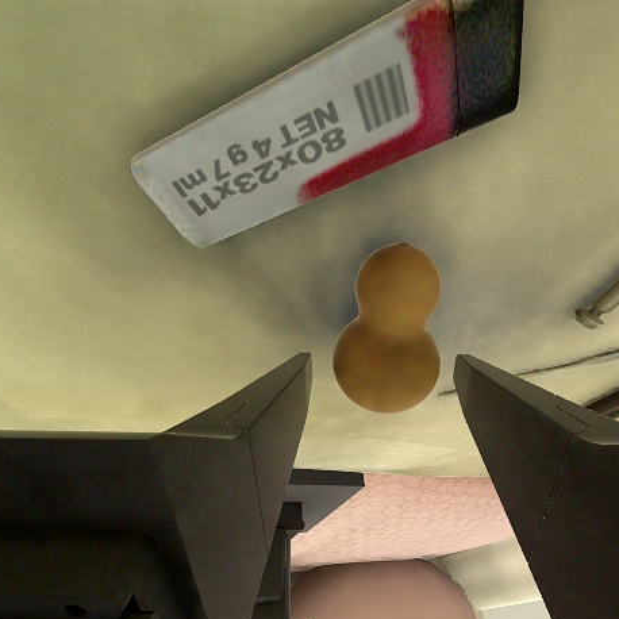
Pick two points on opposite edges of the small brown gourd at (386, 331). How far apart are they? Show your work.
Real size ≈ 4.8 cm
Endpoints: (385, 413), (388, 244)
Size in the image = √((388 - 385)² + (413 - 244)²) = 169 px
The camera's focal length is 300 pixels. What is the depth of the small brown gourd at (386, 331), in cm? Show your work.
Distance from the camera = focal length · real size / size in the image = 300 · 4.8 / 169 = 8.5 cm
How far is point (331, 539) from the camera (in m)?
0.605
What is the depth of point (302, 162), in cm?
6.3
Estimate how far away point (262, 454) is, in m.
0.065
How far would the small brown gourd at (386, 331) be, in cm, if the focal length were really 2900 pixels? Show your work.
Distance from the camera = focal length · real size / size in the image = 2900 · 4.8 / 169 = 82.4 cm
